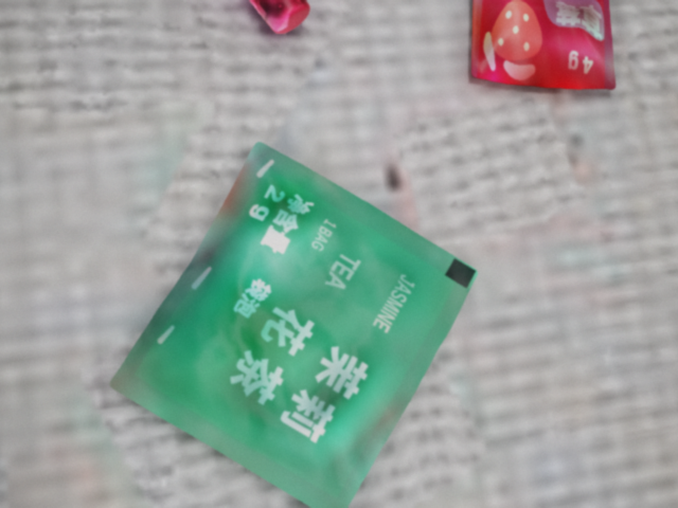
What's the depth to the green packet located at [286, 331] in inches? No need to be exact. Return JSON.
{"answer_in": 12}
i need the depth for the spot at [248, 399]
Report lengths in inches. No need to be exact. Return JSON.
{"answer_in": 12}
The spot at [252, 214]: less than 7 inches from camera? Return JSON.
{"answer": false}
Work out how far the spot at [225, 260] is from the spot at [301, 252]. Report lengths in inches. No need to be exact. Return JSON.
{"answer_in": 1}
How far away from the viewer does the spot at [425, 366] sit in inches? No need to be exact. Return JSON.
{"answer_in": 12}
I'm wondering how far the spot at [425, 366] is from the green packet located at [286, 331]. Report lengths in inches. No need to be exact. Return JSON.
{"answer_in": 2}
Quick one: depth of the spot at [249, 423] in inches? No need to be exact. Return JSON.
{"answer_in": 12}
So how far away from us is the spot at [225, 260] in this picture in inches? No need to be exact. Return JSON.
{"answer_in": 12}
